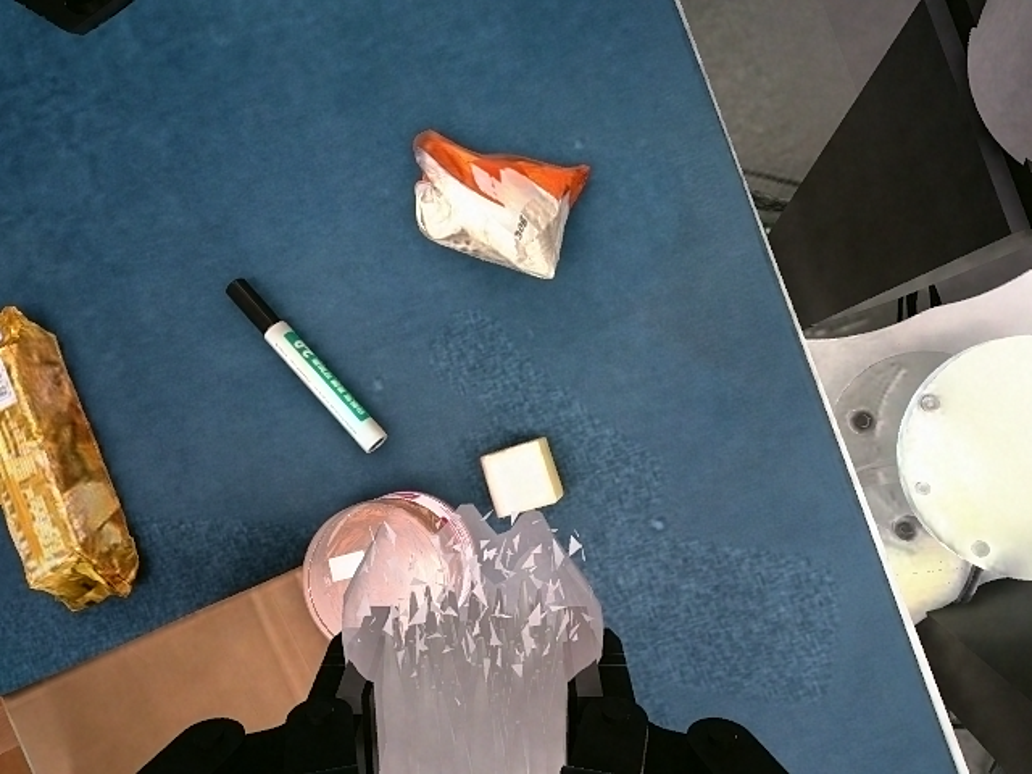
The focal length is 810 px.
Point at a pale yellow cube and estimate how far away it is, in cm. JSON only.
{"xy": [529, 474], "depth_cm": 44.8}
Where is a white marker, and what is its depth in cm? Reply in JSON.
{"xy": [337, 397], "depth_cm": 48.7}
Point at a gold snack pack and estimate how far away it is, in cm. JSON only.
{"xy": [70, 532], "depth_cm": 48.9}
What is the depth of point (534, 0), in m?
0.48
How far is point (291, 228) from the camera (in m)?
0.51
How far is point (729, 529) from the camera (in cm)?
46.1
